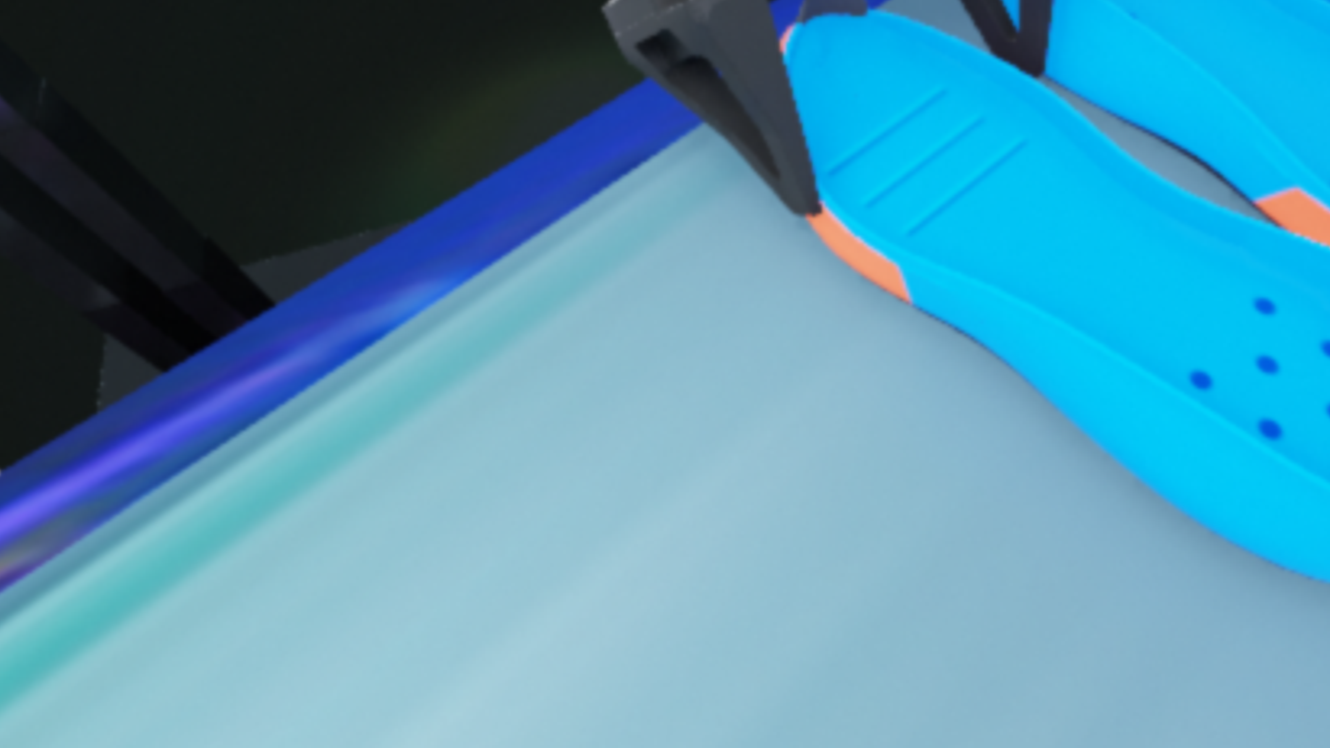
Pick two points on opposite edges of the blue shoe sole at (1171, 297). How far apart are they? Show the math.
True span ≈ 7.5 cm
Endpoints: (1093, 440), (1222, 207)
Span in the image = √((1222 − 1093)² + (440 − 207)²) = 266 px
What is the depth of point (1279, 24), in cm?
27.4
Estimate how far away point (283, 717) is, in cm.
18.4
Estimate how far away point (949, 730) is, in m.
0.179
